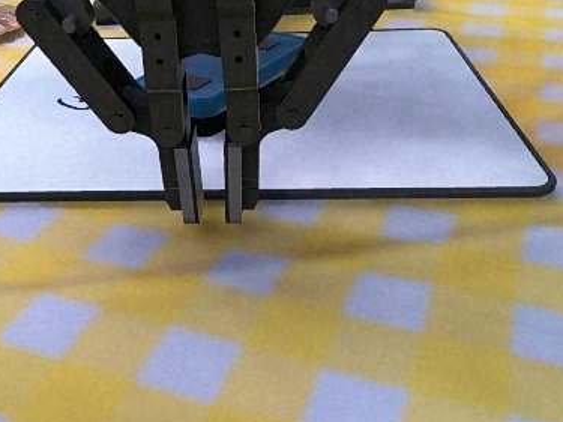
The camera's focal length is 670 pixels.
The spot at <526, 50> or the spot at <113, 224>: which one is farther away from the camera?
The spot at <526, 50>, I'd say.
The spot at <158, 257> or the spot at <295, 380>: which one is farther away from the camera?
The spot at <158, 257>, I'd say.
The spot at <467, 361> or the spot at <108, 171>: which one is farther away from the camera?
The spot at <108, 171>, I'd say.
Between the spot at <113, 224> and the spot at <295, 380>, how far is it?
Roughly 11.8 centimetres in a straight line.
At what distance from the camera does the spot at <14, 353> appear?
Roughly 22.3 centimetres.
